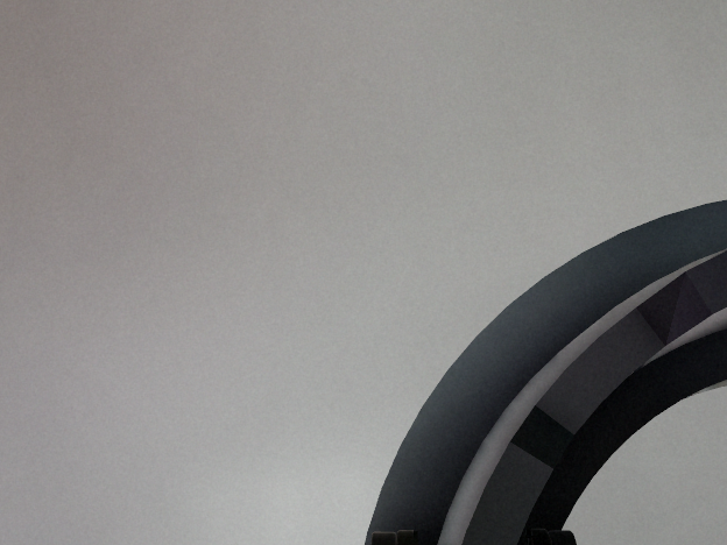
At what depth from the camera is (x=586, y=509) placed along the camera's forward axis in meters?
0.406

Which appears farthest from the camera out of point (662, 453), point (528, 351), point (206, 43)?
point (206, 43)

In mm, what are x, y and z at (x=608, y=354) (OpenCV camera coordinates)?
(24, 8, 123)

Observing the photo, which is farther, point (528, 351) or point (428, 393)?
point (428, 393)

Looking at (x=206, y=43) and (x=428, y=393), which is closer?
(x=428, y=393)

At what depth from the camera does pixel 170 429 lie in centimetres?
41.9

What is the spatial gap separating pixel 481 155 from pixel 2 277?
0.171 meters

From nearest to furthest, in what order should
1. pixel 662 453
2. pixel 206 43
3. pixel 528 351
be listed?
pixel 528 351, pixel 662 453, pixel 206 43

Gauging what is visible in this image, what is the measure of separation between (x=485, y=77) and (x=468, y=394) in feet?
0.955

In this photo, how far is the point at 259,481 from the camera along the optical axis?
414 mm

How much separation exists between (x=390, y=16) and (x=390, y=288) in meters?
0.097

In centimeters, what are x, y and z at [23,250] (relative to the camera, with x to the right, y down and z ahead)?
(-11.8, -0.7, 43.4)

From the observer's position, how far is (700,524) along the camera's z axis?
1.321ft

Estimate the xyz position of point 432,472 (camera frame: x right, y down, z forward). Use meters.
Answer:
(0.009, 0.025, 0.156)

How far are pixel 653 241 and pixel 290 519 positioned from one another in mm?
272

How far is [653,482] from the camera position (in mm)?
406

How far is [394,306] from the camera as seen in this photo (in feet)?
1.385

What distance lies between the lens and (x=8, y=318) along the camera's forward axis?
0.430 meters

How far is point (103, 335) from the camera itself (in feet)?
1.399

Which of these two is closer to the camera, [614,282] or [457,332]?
[614,282]

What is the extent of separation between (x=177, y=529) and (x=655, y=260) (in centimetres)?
28.6

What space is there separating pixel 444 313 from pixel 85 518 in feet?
0.453

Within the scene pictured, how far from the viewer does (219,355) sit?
16.64 inches
